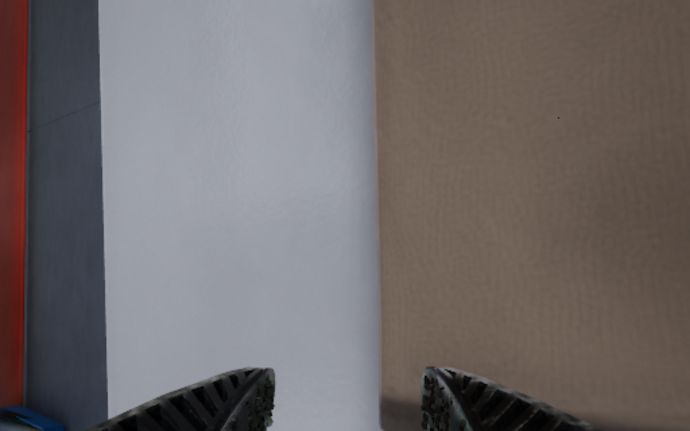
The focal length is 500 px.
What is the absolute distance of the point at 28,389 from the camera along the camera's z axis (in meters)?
1.59

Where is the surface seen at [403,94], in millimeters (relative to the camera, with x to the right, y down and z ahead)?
(18, -36, 150)

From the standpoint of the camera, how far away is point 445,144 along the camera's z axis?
5.53 inches

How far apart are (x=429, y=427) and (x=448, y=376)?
0.038ft

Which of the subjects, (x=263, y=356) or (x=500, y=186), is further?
(x=263, y=356)

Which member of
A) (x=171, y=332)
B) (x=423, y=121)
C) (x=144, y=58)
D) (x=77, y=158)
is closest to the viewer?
(x=423, y=121)

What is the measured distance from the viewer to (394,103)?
0.15 meters

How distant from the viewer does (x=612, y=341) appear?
0.378ft

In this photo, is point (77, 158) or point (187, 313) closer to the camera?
point (187, 313)

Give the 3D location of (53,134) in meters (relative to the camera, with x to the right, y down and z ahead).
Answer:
(-0.976, -0.273, 1.675)

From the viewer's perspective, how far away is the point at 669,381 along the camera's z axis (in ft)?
0.36

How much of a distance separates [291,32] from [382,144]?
0.07 meters

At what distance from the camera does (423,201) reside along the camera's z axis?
0.467 ft

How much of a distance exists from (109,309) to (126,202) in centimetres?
4.7

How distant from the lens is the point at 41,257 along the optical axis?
163.5cm

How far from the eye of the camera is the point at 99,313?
4.787ft

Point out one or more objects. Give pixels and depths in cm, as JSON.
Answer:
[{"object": "blue bin", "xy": [47, 423], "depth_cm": 146.9}]

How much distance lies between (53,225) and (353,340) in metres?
1.74
